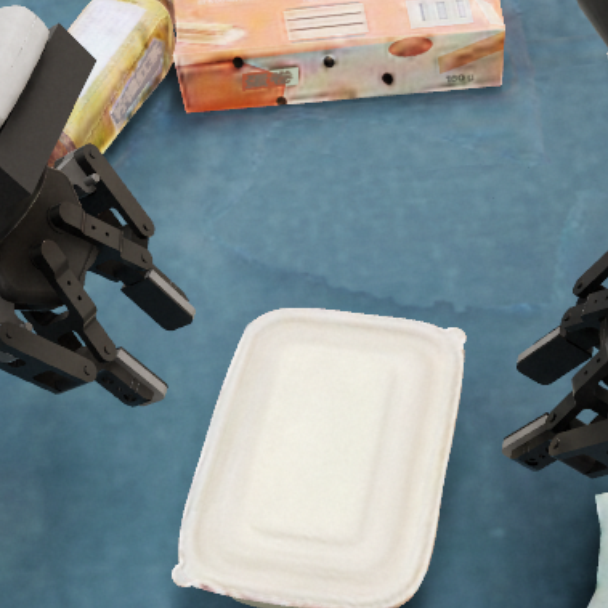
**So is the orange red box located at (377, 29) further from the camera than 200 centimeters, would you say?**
No.

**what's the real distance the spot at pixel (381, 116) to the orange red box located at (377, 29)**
~6.0 centimeters.

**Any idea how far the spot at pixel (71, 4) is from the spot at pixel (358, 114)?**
~25.7 centimeters.

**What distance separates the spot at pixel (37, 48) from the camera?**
~65.7 centimeters.

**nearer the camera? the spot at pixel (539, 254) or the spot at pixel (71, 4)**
The spot at pixel (539, 254).

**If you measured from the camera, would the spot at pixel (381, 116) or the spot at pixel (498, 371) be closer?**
The spot at pixel (498, 371).

